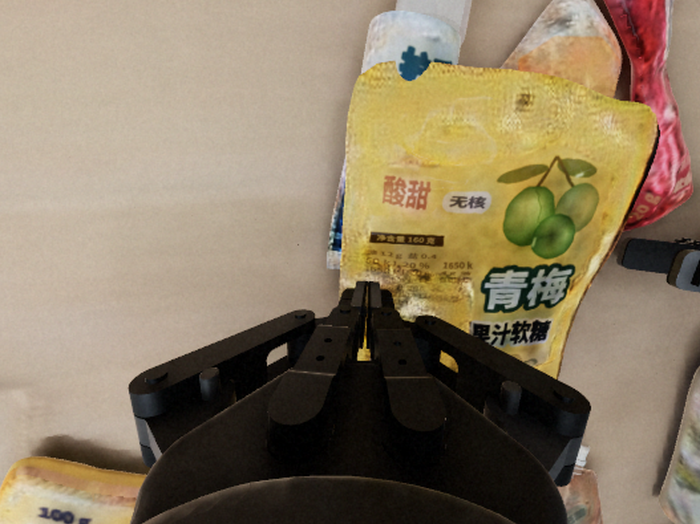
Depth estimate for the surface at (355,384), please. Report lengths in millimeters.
77
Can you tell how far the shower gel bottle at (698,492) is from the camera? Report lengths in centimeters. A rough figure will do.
23
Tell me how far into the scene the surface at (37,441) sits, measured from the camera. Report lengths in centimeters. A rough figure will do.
20
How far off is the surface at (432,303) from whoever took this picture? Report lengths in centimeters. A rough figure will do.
16
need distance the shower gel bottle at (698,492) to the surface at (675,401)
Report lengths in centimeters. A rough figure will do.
8
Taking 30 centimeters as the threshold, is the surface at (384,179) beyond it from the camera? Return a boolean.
false
